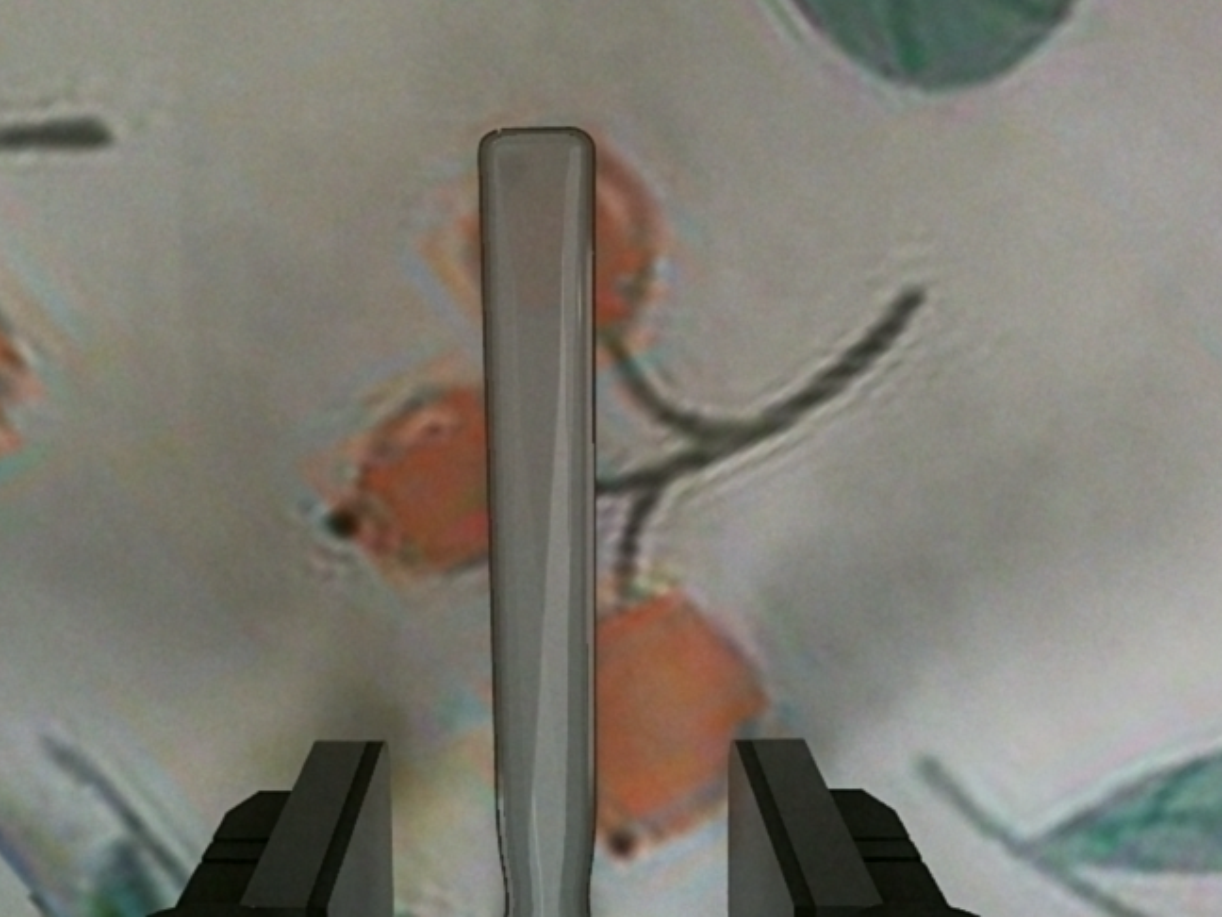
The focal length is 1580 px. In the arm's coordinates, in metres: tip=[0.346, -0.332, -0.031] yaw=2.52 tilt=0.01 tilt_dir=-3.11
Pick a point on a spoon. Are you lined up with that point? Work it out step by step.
Spoon: at (527, 319)
Going straight down, the gripper lands at: (557, 790)
Error right in the picture ≈ -0.002 m
Error up in the picture ≈ 0.049 m
Picture right, in the arm's axes = (cos(yaw), sin(yaw)) = (cos(2.52), sin(2.52)) = (-0.813, 0.582)
Picture up, in the arm's axes = (-sin(yaw), cos(yaw)) = (-0.582, -0.813)
Move = error right * picture right + error up * picture up = -0.002 * (-0.813, 0.582) + 0.049 * (-0.582, -0.813) = (-0.027, -0.041) m
Target = tip + move = (0.346, -0.332) + (-0.027, -0.041) = (0.319, -0.373) m
Distance to move = sqrt((-0.027)^2 + (-0.041)^2) = 0.049 m
Lined up (within 0.02 m)? 0.049 >= 0.02, so no
